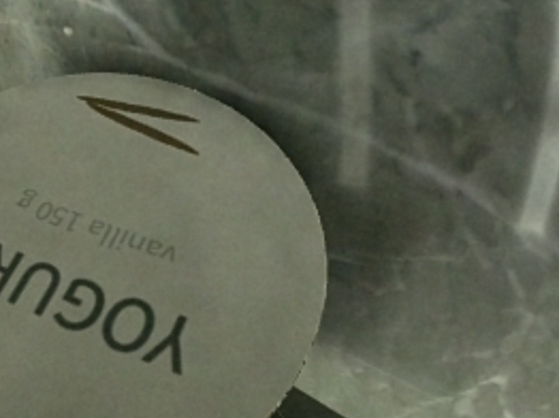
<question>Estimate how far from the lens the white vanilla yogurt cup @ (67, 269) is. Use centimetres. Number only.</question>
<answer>8</answer>
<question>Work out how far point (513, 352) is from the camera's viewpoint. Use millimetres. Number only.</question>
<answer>131</answer>
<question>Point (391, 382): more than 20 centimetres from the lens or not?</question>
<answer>Nope.</answer>
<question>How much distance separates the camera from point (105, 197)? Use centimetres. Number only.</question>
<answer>10</answer>
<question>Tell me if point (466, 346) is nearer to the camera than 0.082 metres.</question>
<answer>Nope.</answer>
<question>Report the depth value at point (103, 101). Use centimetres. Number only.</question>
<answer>11</answer>
